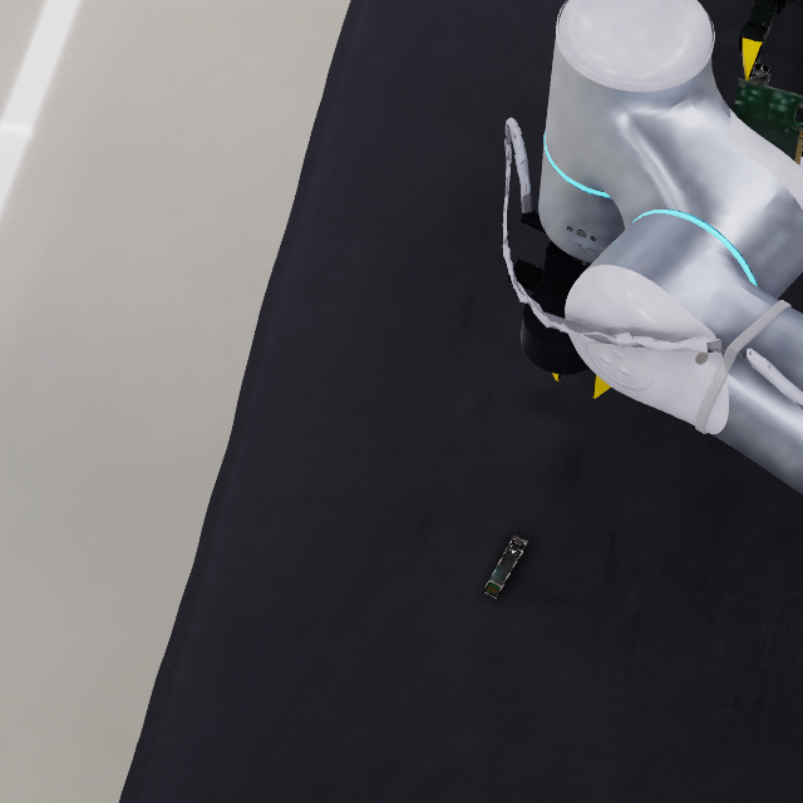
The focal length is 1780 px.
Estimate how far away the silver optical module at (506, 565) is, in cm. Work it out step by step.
Physical span ≈ 5.6 cm
Opposite edges: (490, 595), (521, 538)
Apparent span = sqrt((521 - 490)^2 + (595 - 538)^2) = 65 px
Depth = focal length * physical span / apparent span = 1780 * 5.6 / 65 = 153.4 cm
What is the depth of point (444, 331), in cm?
162.7
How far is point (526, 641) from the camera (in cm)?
149.5
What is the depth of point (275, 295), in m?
1.661
